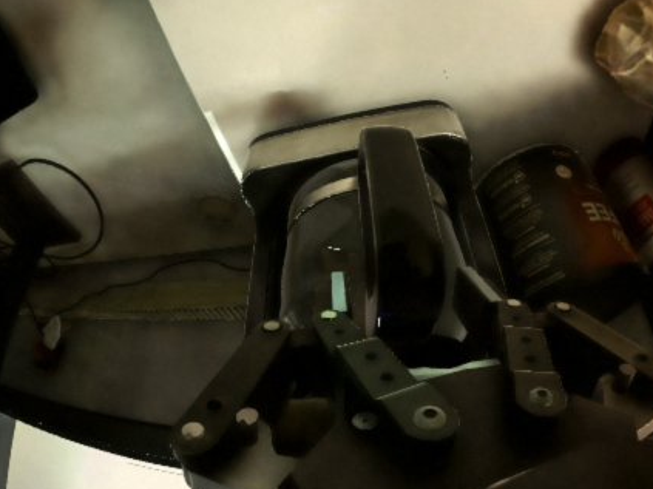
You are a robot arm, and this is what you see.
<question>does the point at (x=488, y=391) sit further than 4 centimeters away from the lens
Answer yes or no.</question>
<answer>Yes.</answer>
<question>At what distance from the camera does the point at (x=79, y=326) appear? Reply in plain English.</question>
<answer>69.1 centimeters, roughly.</answer>
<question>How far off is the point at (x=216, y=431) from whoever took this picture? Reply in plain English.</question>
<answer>The point at (x=216, y=431) sits about 7.1 centimeters away.</answer>
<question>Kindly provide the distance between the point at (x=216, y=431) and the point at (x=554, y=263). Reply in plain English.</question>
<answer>Roughly 28.8 centimeters in a straight line.</answer>
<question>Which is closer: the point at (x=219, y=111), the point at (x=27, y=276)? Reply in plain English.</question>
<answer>That's the point at (x=219, y=111).</answer>
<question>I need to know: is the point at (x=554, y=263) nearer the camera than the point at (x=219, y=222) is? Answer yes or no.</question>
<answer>Yes.</answer>
